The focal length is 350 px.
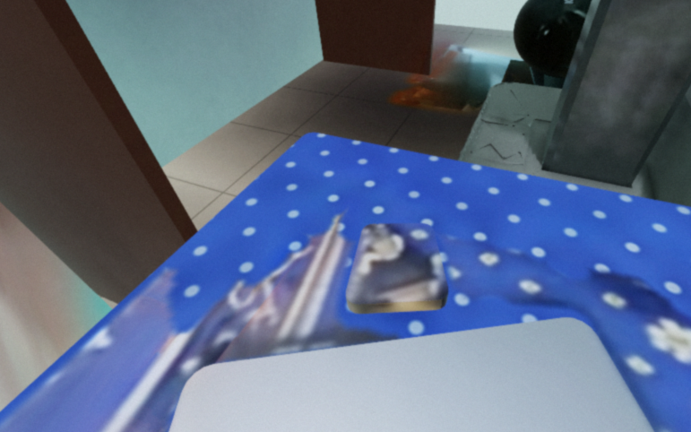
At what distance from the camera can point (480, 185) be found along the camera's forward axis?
209 millimetres

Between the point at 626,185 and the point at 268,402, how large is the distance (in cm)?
54.0

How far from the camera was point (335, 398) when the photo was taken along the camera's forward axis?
12.1cm

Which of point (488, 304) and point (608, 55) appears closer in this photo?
point (488, 304)

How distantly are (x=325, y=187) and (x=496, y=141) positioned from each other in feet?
1.416

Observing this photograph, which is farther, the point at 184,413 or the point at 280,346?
the point at 280,346

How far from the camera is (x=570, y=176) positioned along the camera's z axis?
18.45 inches

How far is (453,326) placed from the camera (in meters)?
0.143

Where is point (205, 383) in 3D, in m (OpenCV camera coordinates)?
(-0.049, 0.060, 0.131)

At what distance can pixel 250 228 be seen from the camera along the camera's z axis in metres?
0.203

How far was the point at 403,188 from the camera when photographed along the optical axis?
214 millimetres

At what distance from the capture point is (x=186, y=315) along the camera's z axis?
165 millimetres

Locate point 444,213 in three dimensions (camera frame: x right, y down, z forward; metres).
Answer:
(0.058, -0.001, 0.194)

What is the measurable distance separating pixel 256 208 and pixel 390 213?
80mm

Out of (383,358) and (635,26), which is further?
(635,26)

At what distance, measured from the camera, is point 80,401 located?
5.64 inches
